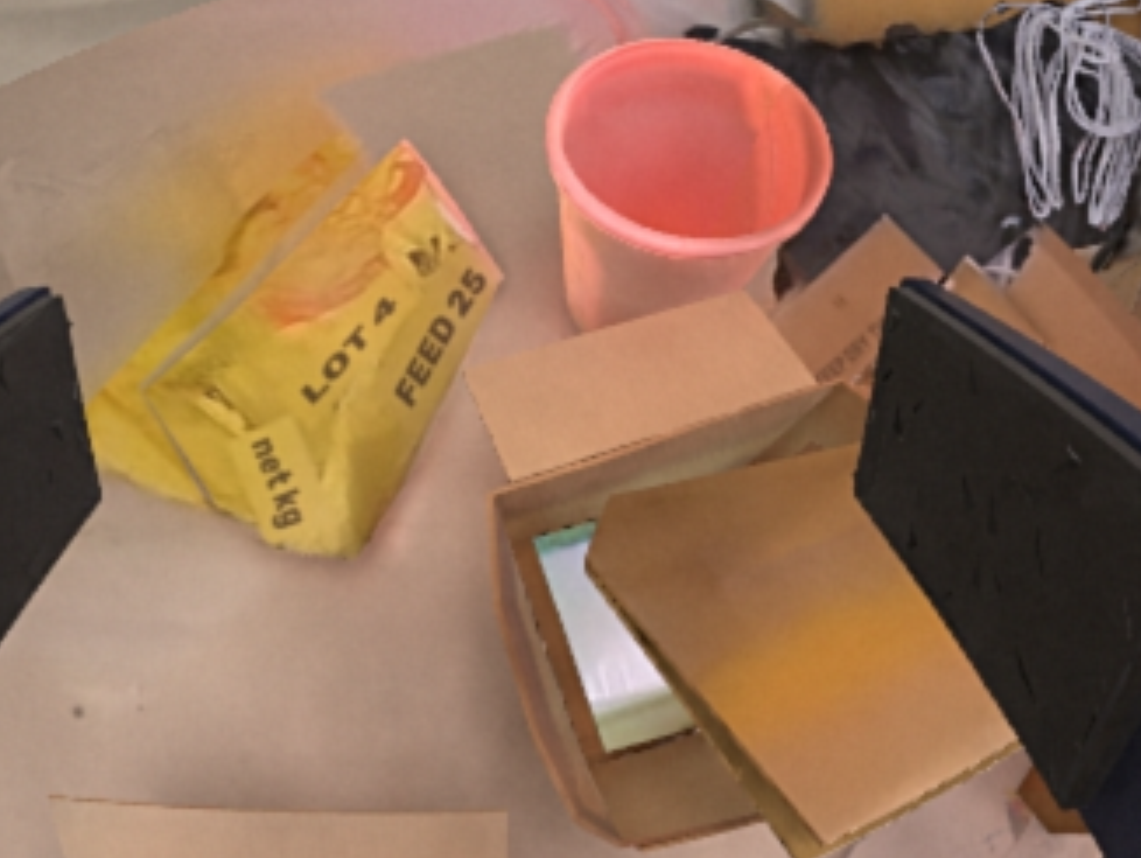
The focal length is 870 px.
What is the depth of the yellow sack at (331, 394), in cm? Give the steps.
Actual span ≈ 41.4 cm
Edges: (217, 506), (482, 248)
Apparent span = √((482 − 217)² + (506 − 248)²) = 370 px
Distance from the camera = focal length × actual span ÷ apparent span = 870 × 41.4 ÷ 370 = 97.3 cm
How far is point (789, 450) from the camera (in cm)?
77.6
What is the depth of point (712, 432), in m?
0.65
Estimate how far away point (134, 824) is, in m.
0.53
